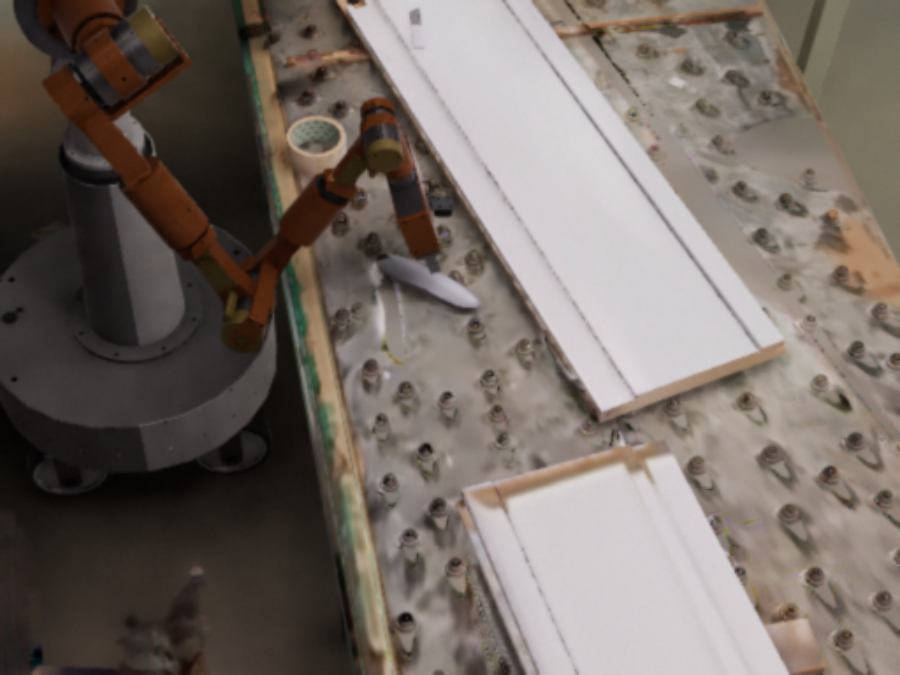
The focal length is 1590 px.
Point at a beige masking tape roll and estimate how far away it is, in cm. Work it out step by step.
Pixel: (313, 129)
Opposite edges: (286, 146), (346, 146)
Apparent size = 346 − 286 = 60 px
Real size ≈ 9.3 cm
Distance from the camera = focal length × real size / apparent size = 1590 × 9.3 / 60 = 246.5 cm
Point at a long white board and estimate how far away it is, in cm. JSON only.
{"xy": [531, 101], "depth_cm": 256.3}
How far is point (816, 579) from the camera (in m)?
2.060
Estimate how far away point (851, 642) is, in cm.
200.6
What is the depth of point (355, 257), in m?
2.409
